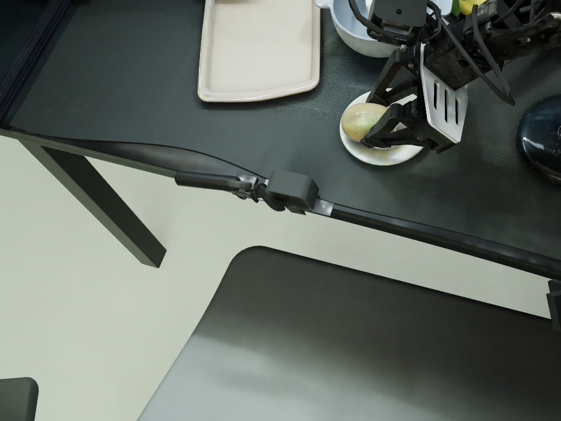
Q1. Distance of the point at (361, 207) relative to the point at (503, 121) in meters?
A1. 0.180 metres

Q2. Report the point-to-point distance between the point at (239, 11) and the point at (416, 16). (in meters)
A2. 0.343 metres

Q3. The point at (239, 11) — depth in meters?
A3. 0.874 metres

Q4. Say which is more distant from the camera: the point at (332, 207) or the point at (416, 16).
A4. The point at (332, 207)

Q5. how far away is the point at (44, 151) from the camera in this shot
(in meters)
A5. 1.138 metres

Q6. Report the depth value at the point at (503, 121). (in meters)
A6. 0.726 metres

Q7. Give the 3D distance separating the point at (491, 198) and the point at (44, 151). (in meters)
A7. 0.765 metres

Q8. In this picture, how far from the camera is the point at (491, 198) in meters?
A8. 0.689 metres

